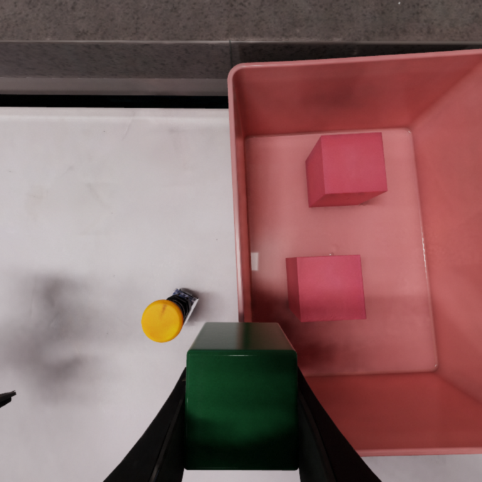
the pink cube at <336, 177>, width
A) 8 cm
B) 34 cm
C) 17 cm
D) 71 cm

A

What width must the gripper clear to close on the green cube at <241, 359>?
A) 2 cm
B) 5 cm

B

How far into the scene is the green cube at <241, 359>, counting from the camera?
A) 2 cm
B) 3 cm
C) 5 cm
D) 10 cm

D

